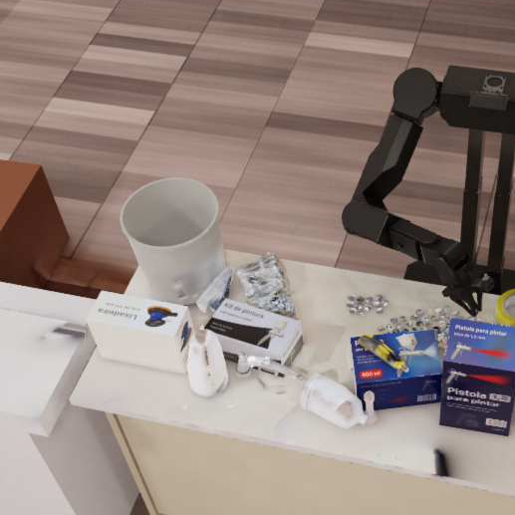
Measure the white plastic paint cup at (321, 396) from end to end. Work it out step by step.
True size ≈ 13.2 cm
Edge pixels: (304, 387), (351, 412)
Apparent size = √((351 - 304)² + (412 - 387)²) = 53 px
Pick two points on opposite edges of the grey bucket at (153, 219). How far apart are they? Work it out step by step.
True size ≈ 24.2 cm
Edge pixels: (136, 258), (218, 222)
Apparent size = √((218 - 136)² + (258 - 222)²) = 90 px
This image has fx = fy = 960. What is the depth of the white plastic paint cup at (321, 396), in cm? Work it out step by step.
Distance = focal length × true size / apparent size = 960 × 13.2 / 53 = 239.1 cm
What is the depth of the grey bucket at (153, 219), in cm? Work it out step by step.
Distance = focal length × true size / apparent size = 960 × 24.2 / 90 = 258.1 cm
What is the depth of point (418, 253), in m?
2.468
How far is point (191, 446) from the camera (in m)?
2.750
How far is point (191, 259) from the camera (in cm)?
252.7
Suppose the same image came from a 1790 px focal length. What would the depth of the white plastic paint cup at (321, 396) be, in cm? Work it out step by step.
Distance = focal length × true size / apparent size = 1790 × 13.2 / 53 = 445.8 cm
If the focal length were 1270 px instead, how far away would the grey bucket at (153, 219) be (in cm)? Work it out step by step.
Distance = focal length × true size / apparent size = 1270 × 24.2 / 90 = 341.5 cm
